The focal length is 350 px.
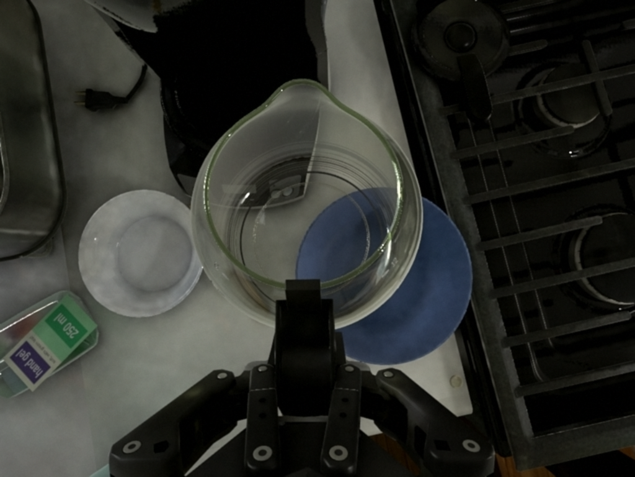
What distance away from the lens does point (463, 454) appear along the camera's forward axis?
0.388ft

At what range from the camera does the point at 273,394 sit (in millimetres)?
144

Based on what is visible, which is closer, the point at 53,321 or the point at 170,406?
the point at 170,406

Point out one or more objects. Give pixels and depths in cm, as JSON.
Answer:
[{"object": "stovetop", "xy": [595, 435], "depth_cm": 34.9}, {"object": "glass coffee carafe", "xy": [336, 200], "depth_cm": 31.0}, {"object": "power cord", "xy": [93, 98], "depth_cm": 40.8}, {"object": "white dish", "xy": [135, 259], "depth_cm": 40.1}, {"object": "round lid", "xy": [472, 45], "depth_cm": 38.2}]

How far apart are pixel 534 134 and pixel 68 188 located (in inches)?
21.13

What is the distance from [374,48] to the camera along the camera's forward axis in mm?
424

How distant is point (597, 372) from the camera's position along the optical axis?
35.4 cm

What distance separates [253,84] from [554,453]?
19.20 inches

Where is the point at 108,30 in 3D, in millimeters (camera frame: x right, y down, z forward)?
(-260, -258, 430)

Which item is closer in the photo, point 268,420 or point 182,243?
point 268,420

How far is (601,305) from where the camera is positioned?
41.8 cm

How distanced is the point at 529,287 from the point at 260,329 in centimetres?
29.3

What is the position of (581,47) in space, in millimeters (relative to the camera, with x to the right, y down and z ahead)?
(298, -215, 390)

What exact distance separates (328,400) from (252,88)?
1.038 feet

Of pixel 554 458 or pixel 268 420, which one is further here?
pixel 554 458

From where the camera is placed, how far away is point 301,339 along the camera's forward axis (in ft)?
0.574

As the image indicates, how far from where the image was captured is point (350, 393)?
0.475ft

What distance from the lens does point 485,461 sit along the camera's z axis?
0.117 m
